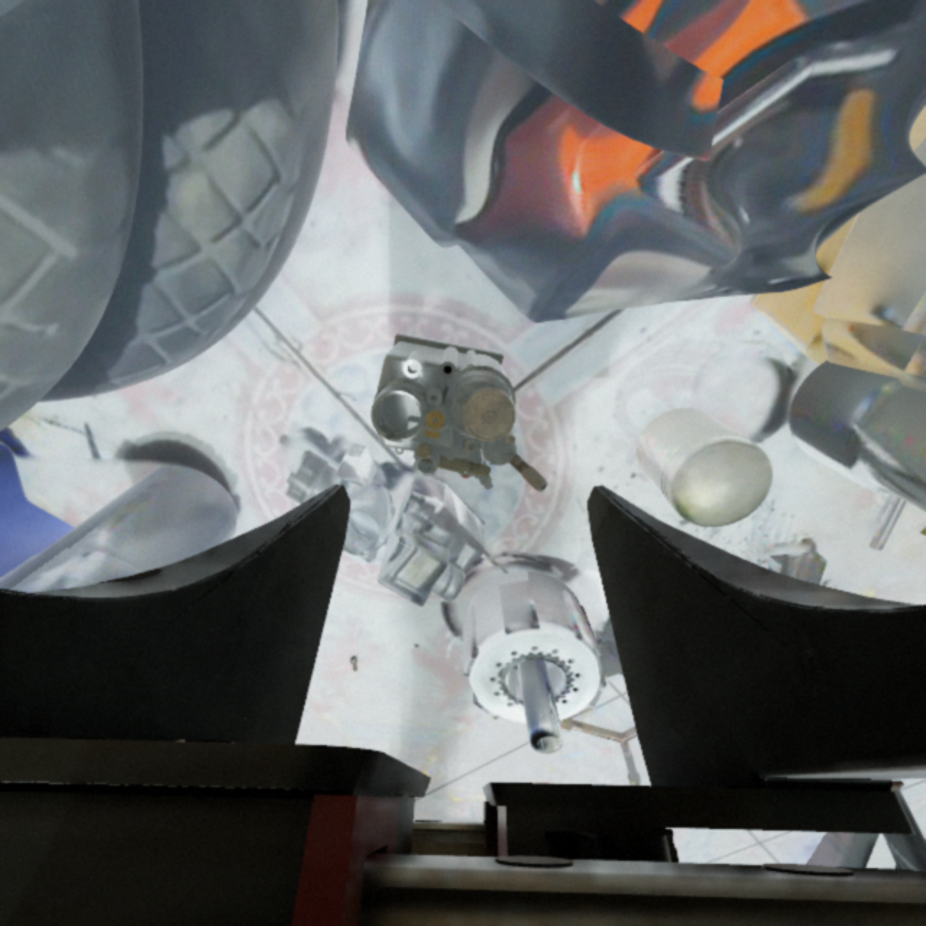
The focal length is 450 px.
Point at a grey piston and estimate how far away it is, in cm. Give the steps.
Position in the image: (702, 491)
Endpoints: (674, 509), (729, 427)
Apparent size = √((729 − 674)² + (509 − 427)²) = 99 px
Real size ≈ 5.8 cm
Depth = focal length × real size ÷ apparent size = 450 × 5.8 ÷ 99 = 26.4 cm
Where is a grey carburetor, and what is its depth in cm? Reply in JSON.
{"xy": [462, 397], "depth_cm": 21.9}
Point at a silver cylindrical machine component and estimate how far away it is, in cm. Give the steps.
Position in the image: (543, 634)
Endpoints: (469, 605), (596, 702)
Apparent size = √((596 − 469)² + (702 − 605)²) = 160 px
Real size ≈ 11.3 cm
Depth = focal length × real size ÷ apparent size = 450 × 11.3 ÷ 160 = 31.8 cm
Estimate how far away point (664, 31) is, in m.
0.192
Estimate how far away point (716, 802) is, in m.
0.067
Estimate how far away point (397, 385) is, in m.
0.221
